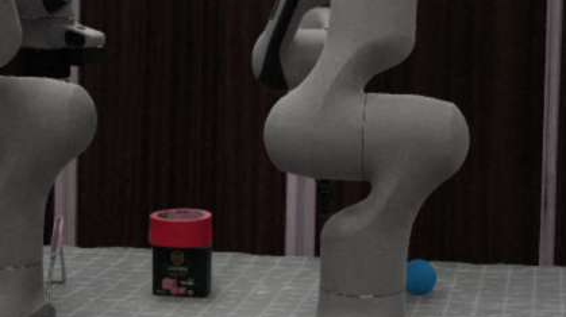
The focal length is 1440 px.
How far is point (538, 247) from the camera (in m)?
2.900
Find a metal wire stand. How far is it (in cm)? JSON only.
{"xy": [56, 240], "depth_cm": 233.4}
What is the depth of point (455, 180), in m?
2.855
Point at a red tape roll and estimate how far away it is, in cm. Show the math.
Location: (170, 235)
Endpoints: (150, 227), (212, 227)
Size in pixels = 212 - 150 = 62 px
Physical size ≈ 9.9 cm
Distance from the camera = focal length * physical size / size in pixels = 1440 * 9.9 / 62 = 229.9 cm
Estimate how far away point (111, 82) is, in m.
2.863
